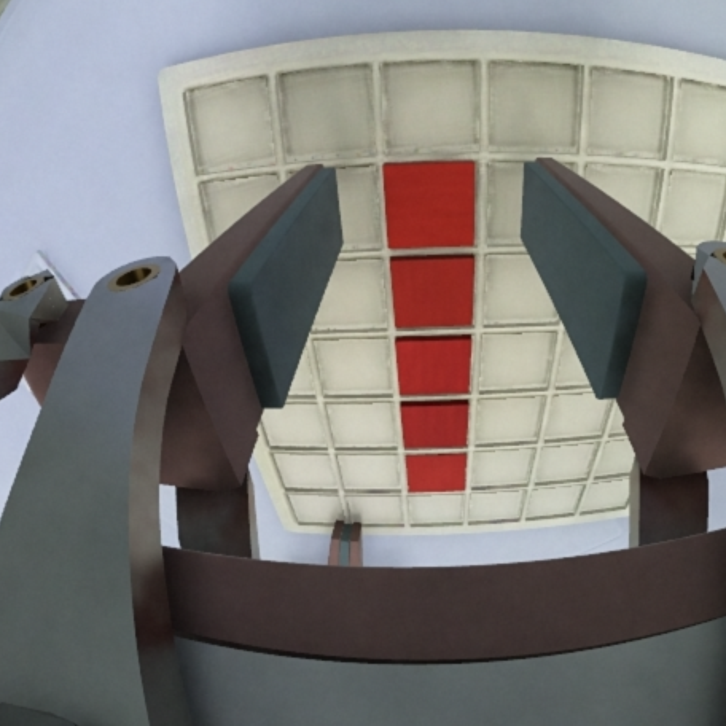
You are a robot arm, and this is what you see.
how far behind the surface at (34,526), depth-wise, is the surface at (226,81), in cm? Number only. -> 9.1
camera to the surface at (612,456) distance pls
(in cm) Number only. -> 18.6
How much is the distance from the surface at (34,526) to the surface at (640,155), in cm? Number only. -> 15.2
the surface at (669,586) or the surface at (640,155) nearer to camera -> surface at (669,586)
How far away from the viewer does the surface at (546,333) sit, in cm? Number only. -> 15.1
